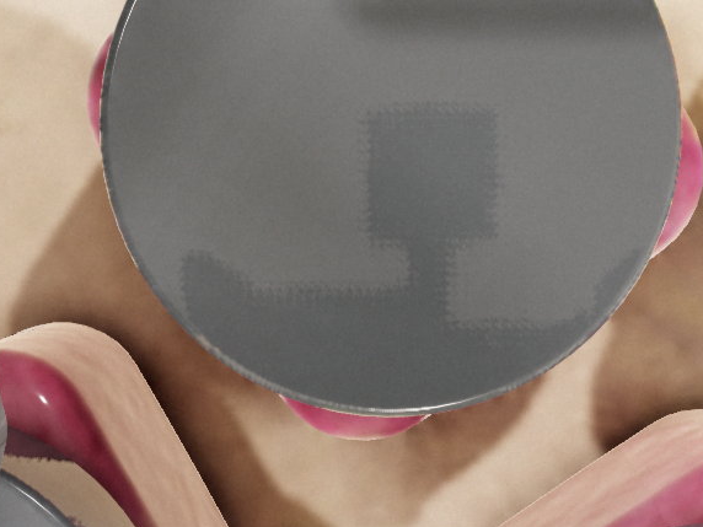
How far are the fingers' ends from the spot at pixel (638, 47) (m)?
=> 0.07
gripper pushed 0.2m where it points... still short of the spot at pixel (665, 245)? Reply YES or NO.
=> NO
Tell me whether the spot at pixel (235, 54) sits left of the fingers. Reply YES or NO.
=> YES
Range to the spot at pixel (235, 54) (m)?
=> 0.16
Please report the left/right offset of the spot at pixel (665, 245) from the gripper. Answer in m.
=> 0.04 to the right
